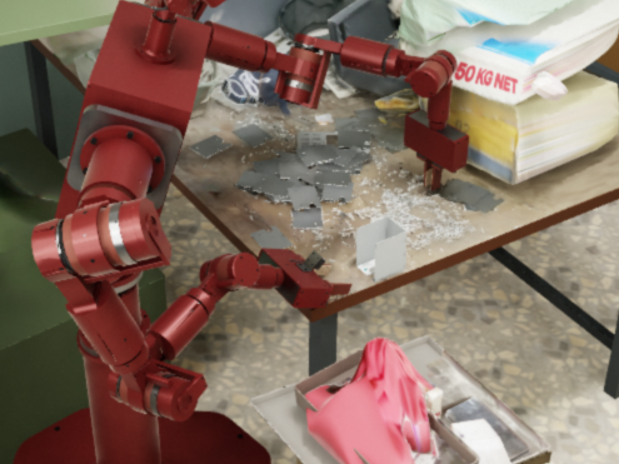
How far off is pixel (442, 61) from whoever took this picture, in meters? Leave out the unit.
2.46
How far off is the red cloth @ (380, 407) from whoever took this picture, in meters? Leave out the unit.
2.24
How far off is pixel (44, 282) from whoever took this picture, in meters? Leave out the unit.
2.90
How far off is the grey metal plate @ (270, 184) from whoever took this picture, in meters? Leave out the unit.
2.67
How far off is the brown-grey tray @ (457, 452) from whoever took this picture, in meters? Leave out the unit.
2.25
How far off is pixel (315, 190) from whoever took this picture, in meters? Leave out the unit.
2.66
